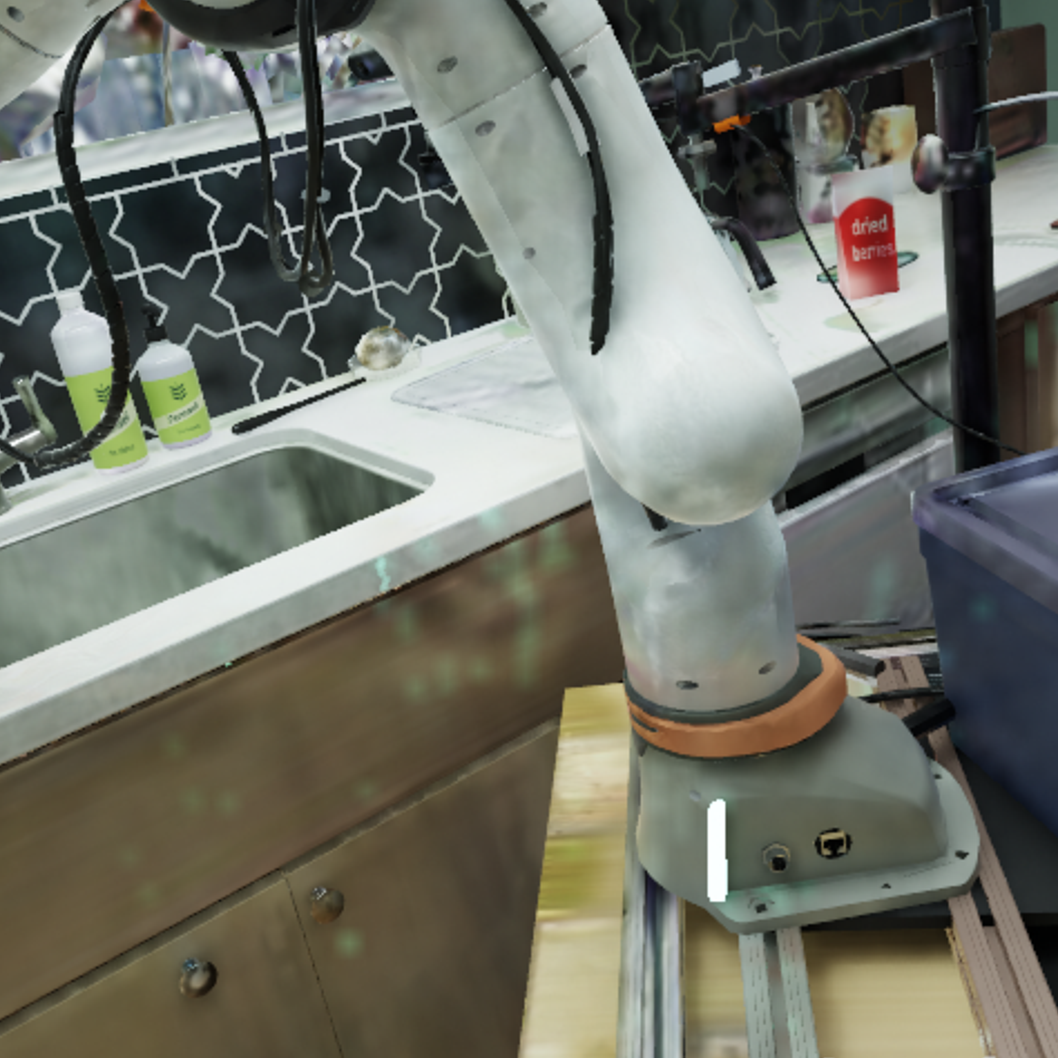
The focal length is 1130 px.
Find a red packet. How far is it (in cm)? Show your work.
Pixel: (869, 275)
Opposite edges: (861, 169), (869, 296)
Apparent size = √((869 − 861)² + (296 − 169)²) = 127 px
Actual size ≈ 15.6 cm
Distance from the camera = focal length × actual size / apparent size = 1130 × 15.6 / 127 = 138.8 cm
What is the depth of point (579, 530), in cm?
109.7
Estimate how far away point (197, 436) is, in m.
1.42
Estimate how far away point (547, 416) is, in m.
1.23
